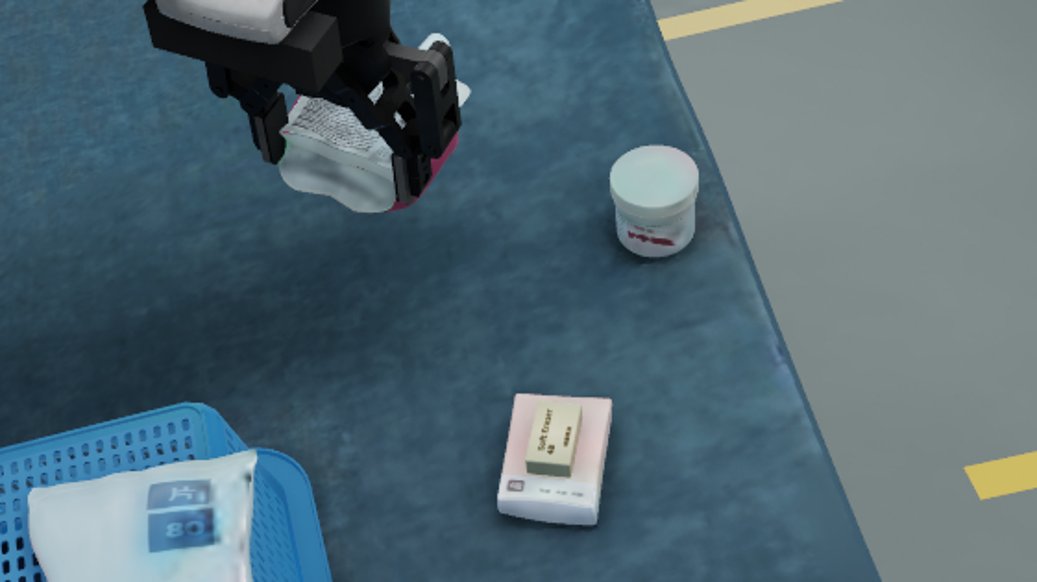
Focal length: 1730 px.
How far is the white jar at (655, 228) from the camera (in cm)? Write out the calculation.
True size ≈ 4.7 cm
Edges: (617, 229), (694, 227)
Size in the image = √((694 − 617)² + (229 − 227)²) = 77 px
Depth = focal length × true size / size in the image = 1730 × 4.7 / 77 = 105.6 cm
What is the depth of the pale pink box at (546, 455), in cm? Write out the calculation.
True size ≈ 5.5 cm
Edges: (506, 450), (604, 464)
Size in the image = √((604 − 506)² + (464 − 450)²) = 99 px
Depth = focal length × true size / size in the image = 1730 × 5.5 / 99 = 96.1 cm
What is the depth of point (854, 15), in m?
2.293
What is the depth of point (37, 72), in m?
1.258
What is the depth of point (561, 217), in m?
1.101
